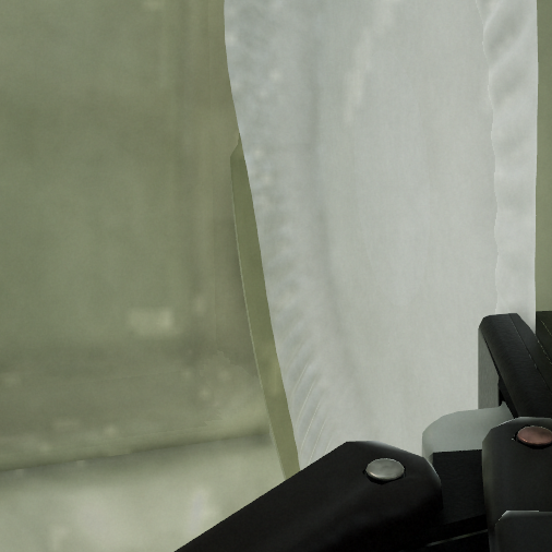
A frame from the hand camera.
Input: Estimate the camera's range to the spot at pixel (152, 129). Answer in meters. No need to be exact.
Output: Approximately 0.43 m.
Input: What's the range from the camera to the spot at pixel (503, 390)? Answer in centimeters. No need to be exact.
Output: Approximately 15 cm.
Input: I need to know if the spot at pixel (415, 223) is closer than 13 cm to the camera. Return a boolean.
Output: False
